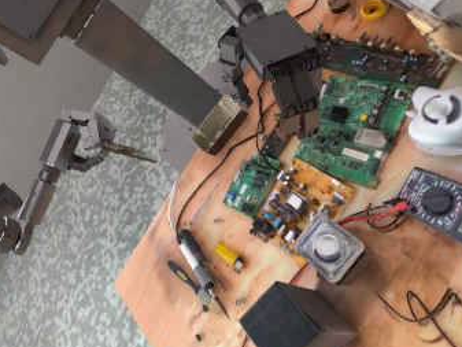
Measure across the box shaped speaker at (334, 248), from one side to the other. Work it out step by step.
True size ≈ 7.3 cm
Edges: (318, 270), (347, 232)
Size in the image = sqrt((347 - 318)^2 + (270 - 232)^2) = 48 px
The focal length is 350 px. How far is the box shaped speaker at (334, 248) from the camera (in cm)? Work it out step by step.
Depth = focal length * true size / size in the image = 350 * 7.3 / 48 = 53.2 cm
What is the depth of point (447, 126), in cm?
49.0
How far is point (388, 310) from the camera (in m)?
0.51
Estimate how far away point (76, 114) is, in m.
0.78
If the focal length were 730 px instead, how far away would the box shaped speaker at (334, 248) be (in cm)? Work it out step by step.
Depth = focal length * true size / size in the image = 730 * 7.3 / 48 = 111.0 cm
